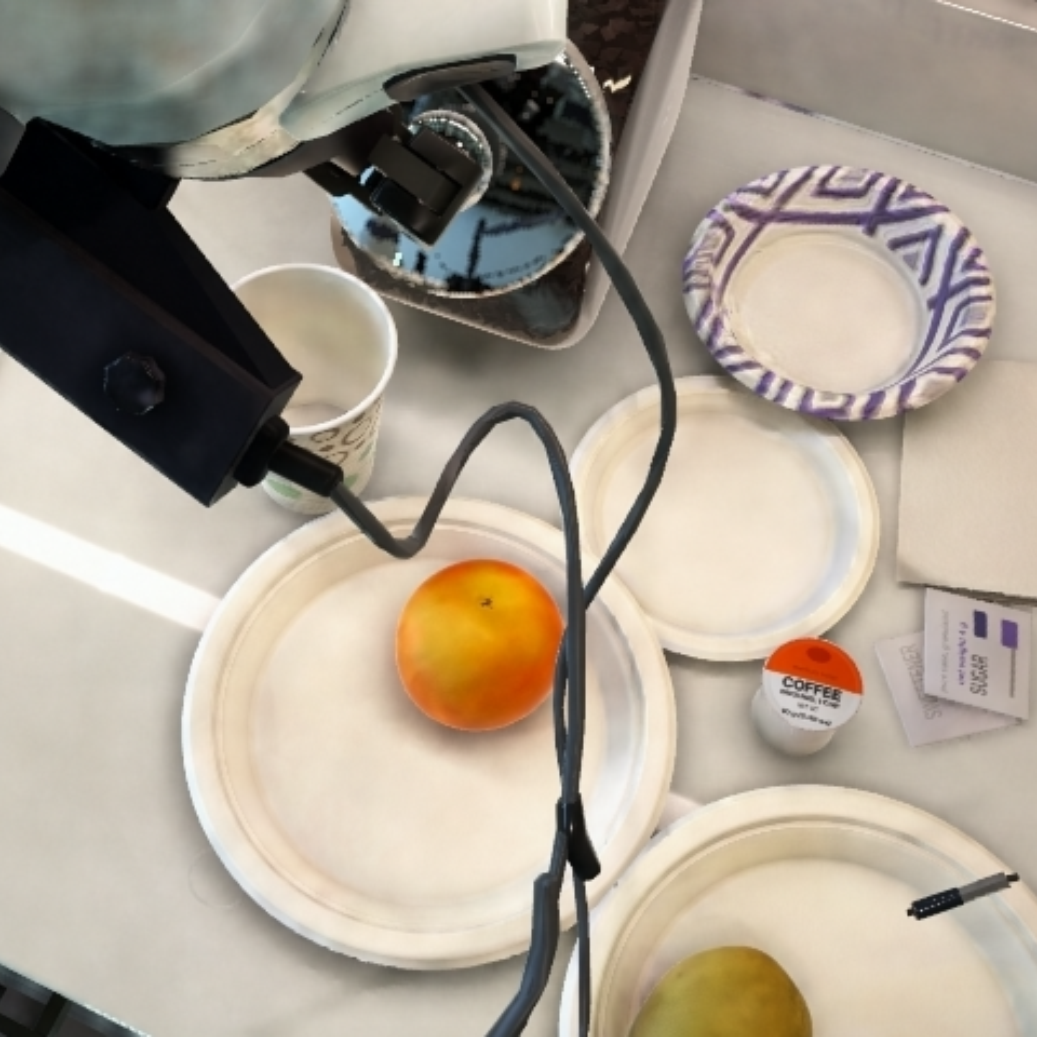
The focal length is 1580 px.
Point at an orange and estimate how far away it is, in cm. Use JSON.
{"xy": [459, 638], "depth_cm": 69.4}
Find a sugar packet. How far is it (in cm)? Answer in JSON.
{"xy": [934, 716], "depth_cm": 71.9}
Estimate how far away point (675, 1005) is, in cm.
62.7
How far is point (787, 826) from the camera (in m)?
0.690
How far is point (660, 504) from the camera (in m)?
0.774
